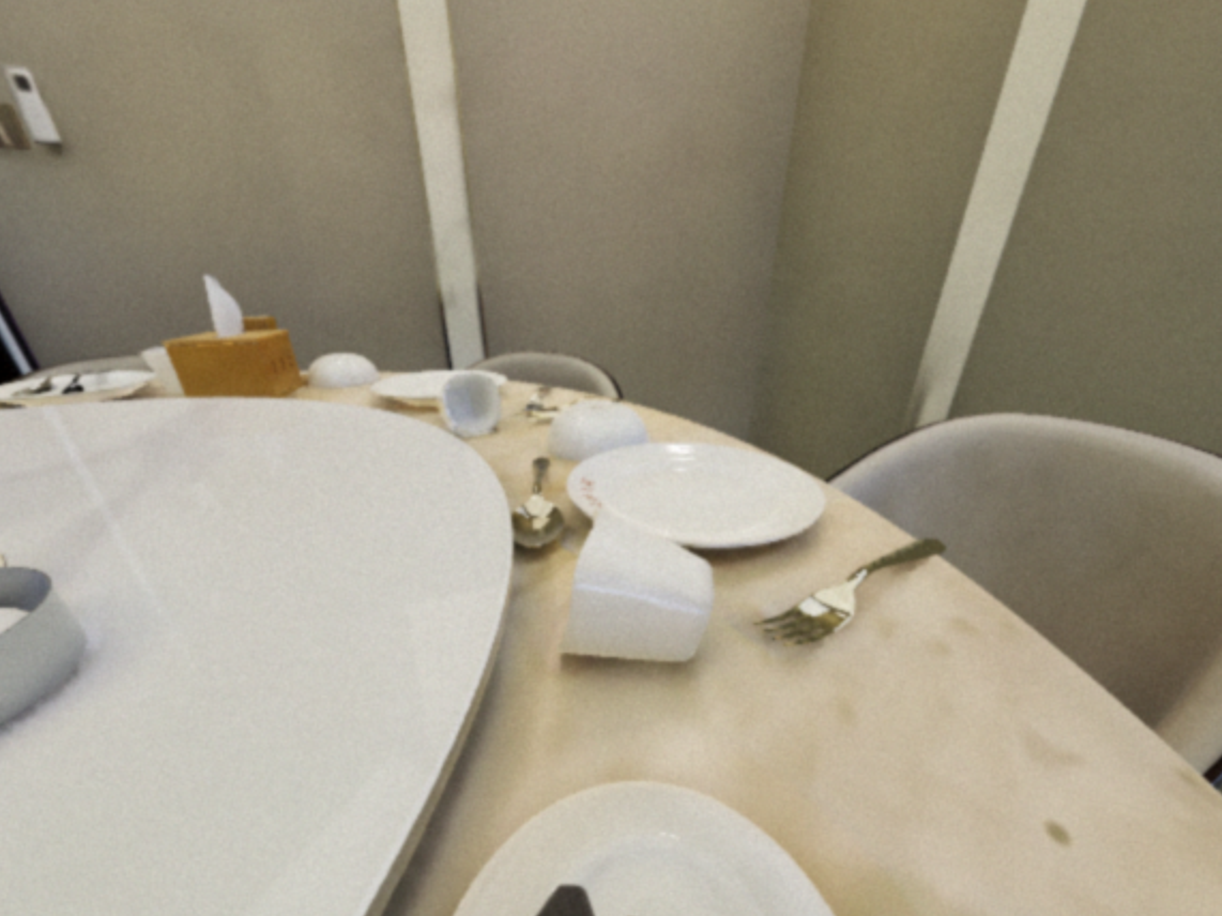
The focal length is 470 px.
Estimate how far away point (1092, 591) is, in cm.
55.9
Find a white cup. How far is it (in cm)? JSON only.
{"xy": [643, 615], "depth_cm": 21.4}
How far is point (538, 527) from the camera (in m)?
0.362
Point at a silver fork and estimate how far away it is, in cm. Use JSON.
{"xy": [837, 606], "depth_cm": 27.2}
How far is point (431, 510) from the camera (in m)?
0.332
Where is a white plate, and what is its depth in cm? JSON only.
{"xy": [645, 489], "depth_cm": 41.6}
